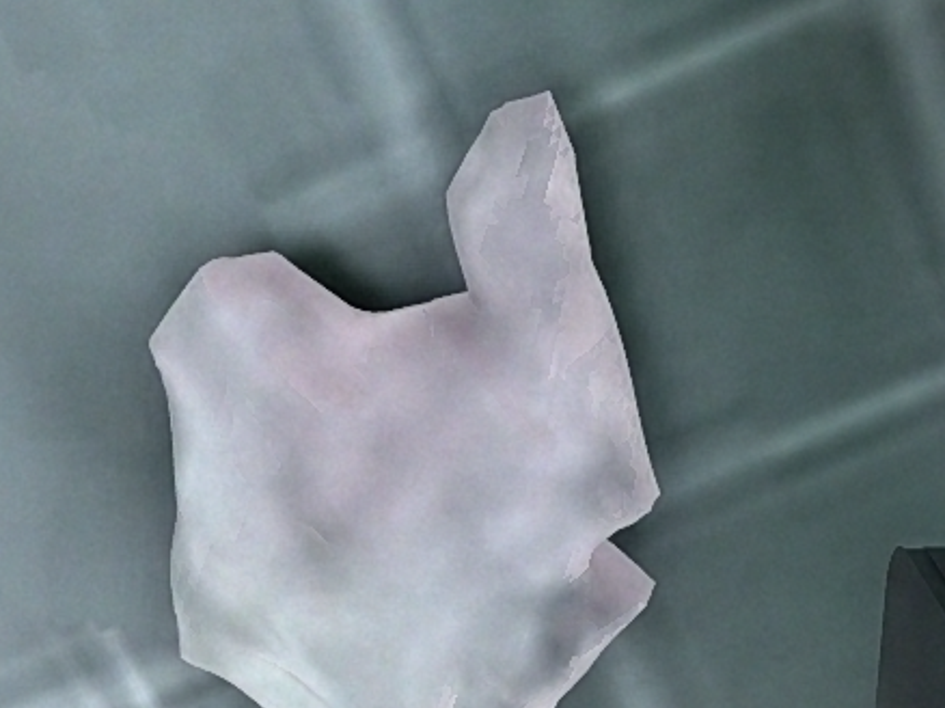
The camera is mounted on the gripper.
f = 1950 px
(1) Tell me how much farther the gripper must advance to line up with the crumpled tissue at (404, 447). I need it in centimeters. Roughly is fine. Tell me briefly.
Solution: 2 cm from the fingertips.
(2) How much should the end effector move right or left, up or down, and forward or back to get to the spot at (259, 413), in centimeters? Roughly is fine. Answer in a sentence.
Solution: 1 cm left, 1 cm up and 2 cm forward to get there.
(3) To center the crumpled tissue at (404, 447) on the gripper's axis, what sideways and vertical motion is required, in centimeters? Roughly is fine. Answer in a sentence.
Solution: Slide 0 cm left and 1 cm up.
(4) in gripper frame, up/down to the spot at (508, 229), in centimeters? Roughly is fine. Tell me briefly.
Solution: Should be 3 cm up.
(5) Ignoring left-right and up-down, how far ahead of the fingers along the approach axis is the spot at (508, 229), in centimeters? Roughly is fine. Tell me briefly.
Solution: 2 cm from the fingertips.
